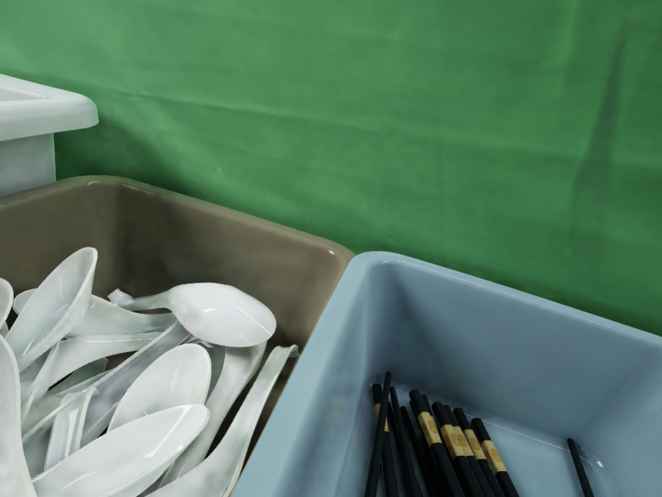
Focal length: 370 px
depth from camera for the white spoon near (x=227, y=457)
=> Approx. 175 mm
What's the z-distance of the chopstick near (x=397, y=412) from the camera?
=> Approx. 239 mm
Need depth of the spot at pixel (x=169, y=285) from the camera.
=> Approx. 289 mm
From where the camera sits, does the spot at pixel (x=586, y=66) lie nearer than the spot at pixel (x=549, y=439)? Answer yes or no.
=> Yes
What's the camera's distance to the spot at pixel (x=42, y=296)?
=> Approx. 206 mm
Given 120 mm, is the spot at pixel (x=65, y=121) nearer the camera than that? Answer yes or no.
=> No
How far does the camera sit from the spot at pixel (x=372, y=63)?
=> Approx. 227 mm
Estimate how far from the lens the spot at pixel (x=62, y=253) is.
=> Approx. 261 mm
